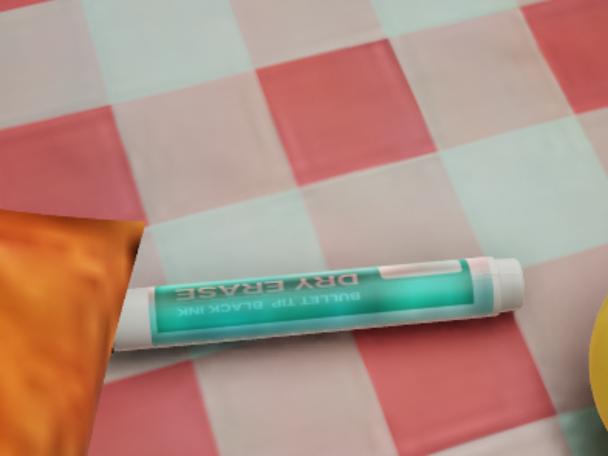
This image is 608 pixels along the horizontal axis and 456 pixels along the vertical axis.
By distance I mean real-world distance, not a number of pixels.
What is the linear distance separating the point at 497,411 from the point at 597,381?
0.035 metres

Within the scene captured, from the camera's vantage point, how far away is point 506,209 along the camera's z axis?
333mm

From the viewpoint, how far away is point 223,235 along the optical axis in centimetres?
32.8

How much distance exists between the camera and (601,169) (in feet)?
1.117

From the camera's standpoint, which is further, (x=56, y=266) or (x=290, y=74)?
(x=290, y=74)

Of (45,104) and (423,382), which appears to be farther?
(45,104)

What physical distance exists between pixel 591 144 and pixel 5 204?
15.9 cm

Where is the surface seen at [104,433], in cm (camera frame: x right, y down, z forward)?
(-4.8, 4.9, 30.0)

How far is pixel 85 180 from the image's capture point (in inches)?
13.22

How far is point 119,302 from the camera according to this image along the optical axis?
20.7 centimetres

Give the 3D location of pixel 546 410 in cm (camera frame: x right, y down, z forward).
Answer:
(6.0, 4.5, 30.5)

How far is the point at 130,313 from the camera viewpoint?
0.299 m

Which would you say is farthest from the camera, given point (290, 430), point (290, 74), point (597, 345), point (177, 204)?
point (290, 74)

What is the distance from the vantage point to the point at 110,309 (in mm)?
204

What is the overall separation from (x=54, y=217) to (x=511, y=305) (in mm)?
138

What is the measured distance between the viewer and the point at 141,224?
0.215 m

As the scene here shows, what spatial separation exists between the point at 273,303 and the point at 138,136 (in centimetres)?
7.1
